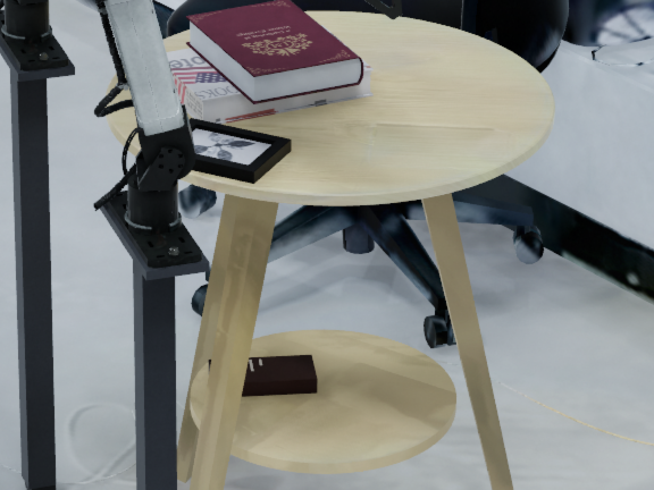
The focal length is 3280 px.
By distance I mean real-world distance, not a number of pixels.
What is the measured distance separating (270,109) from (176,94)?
1.506 ft

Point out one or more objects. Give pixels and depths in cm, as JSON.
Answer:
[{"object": "dark red hardcover book", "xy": [305, 52], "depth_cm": 439.9}, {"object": "dark brown small box", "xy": [259, 370], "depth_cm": 469.2}]

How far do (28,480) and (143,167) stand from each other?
975mm

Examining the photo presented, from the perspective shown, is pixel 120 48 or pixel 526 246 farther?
pixel 526 246

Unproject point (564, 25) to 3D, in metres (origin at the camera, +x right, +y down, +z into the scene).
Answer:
(0.386, -0.356, 5.319)

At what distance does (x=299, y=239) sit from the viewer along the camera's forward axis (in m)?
5.443

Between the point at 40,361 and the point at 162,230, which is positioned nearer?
the point at 162,230

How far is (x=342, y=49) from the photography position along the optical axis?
4411 mm

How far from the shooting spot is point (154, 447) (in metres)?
4.172

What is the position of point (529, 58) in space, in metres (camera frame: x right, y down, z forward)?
(0.323, -0.298, 5.224)

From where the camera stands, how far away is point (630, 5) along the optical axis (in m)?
5.429

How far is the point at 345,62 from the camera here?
4.390m

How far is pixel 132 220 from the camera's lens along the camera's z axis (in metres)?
4.032

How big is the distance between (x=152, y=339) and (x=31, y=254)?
25.48 inches

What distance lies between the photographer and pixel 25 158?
15.211ft

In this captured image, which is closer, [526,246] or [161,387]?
[161,387]

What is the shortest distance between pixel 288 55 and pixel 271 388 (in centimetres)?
53.8

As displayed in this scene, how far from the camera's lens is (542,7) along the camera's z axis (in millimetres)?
5236
